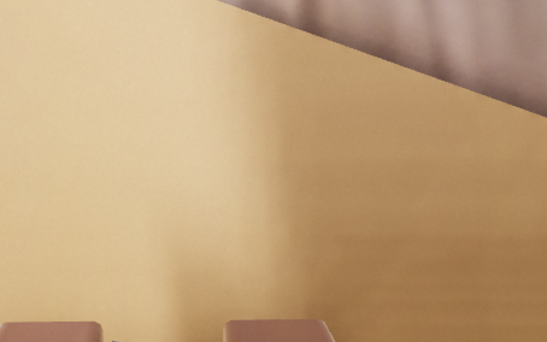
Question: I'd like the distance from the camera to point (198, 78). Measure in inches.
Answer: 3.9 in

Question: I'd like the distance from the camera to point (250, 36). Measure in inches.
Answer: 3.9 in

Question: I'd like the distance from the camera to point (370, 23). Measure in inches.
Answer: 4.1 in

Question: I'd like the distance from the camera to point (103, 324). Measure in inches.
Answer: 4.2 in

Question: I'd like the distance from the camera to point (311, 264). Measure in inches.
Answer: 4.2 in

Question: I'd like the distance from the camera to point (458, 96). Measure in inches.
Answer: 4.0 in

